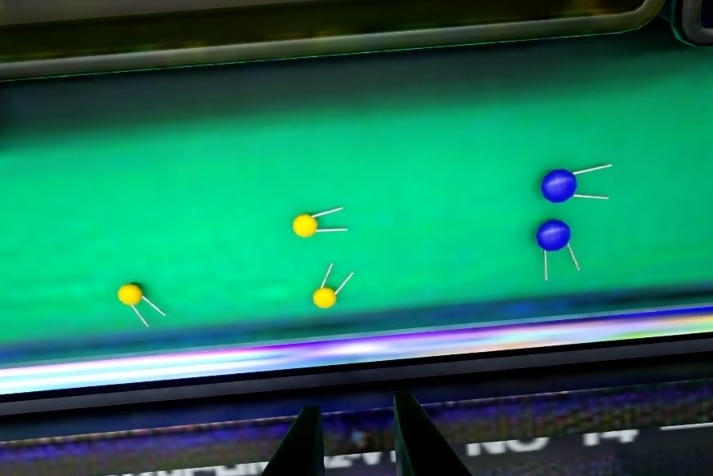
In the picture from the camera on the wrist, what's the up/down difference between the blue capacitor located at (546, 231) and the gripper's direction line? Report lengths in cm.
up: 3.1 cm
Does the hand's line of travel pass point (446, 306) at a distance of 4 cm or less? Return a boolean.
true
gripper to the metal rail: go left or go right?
right
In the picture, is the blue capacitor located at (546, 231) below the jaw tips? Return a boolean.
false
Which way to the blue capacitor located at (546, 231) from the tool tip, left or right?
right
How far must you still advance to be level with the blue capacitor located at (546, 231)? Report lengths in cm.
1.8 cm
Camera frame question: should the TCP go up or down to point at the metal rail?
up
